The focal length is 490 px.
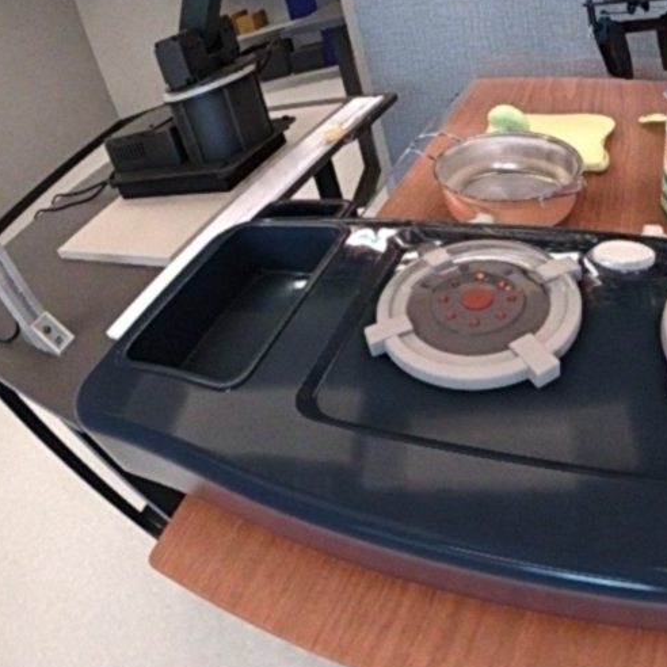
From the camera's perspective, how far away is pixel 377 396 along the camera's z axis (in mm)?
169

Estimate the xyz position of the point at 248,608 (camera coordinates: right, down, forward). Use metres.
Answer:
(-0.035, 0.104, 0.165)

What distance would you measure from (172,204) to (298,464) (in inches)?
14.95

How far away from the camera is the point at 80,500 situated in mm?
1166

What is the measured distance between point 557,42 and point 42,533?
5.101ft

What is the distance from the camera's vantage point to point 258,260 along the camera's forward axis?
296 millimetres

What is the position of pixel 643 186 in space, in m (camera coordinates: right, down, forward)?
(0.213, -0.101, 0.279)

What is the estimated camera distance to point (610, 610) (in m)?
0.108

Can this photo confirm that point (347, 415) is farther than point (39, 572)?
No

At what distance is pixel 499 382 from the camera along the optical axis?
0.505 ft

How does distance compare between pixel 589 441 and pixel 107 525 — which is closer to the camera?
pixel 589 441

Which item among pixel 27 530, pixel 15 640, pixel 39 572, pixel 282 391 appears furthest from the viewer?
pixel 27 530

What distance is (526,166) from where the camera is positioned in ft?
1.051

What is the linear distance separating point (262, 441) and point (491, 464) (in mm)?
76

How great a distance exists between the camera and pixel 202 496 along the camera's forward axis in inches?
7.81

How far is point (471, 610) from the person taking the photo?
0.142 metres

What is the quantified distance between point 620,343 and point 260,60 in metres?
0.411
